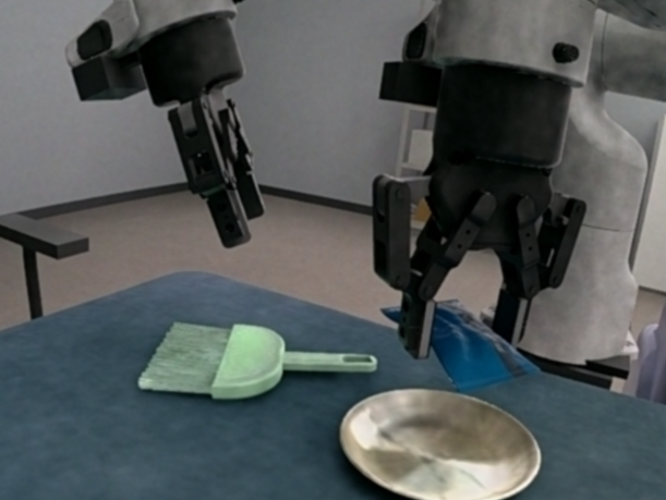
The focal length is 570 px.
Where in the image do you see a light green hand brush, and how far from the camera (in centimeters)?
[188, 360], 46.2 centimeters

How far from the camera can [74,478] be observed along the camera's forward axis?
0.310 metres

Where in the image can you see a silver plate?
[425,460]

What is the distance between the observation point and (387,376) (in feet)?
1.591

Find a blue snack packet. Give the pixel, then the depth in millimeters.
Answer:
(461, 355), 316 millimeters

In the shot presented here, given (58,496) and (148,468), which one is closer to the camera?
(58,496)

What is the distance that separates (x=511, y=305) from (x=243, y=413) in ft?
0.689

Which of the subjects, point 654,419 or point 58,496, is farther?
point 654,419

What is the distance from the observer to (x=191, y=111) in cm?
35.5

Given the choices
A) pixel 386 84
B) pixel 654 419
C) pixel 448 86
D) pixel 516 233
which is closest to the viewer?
pixel 448 86

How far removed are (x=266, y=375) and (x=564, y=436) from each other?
240mm

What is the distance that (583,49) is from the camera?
0.866ft

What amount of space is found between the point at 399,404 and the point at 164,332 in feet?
0.795

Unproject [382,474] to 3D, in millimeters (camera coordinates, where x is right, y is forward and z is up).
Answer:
(29, 344, -144)

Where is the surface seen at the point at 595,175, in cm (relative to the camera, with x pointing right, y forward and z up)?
(24.8, 49.6, 7.3)

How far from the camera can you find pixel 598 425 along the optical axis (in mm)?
419

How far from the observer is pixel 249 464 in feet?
1.143

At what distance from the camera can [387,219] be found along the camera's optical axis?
29.2cm

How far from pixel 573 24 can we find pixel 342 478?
0.984ft

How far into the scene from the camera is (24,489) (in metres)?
0.291
